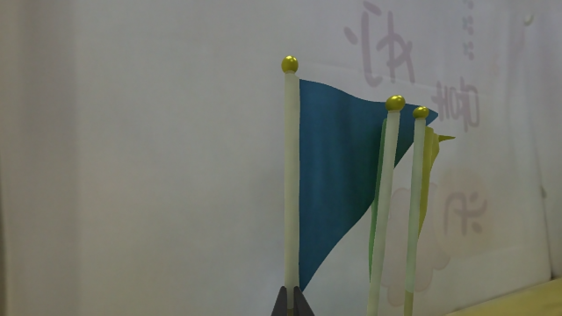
To get my fingers lined up with the yellow flag @ (421, 155), which way and how far do I move sideways (centimetres)? Use signs: + is left.
-9.9

My camera shows the yellow flag @ (421, 155); should I move up or down in this frame to point straight at it?
up

